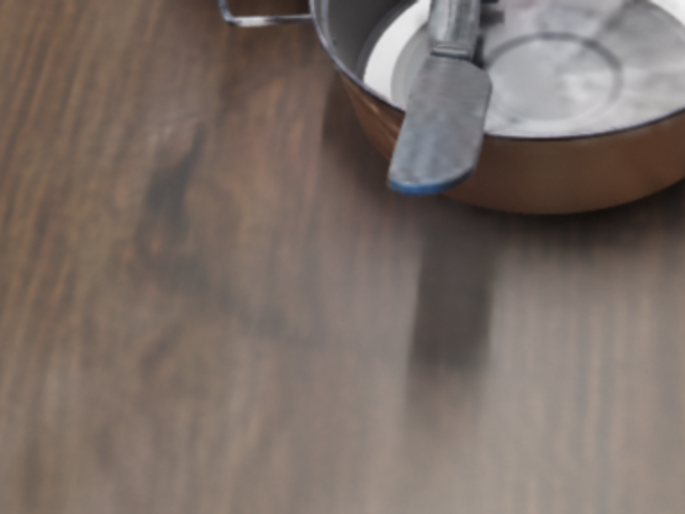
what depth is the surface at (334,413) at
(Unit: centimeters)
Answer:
36.8 centimeters
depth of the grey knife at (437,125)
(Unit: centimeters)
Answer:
36.6 centimeters
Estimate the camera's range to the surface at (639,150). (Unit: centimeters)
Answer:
38.1 centimeters
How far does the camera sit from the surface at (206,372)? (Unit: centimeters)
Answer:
37.8 centimeters
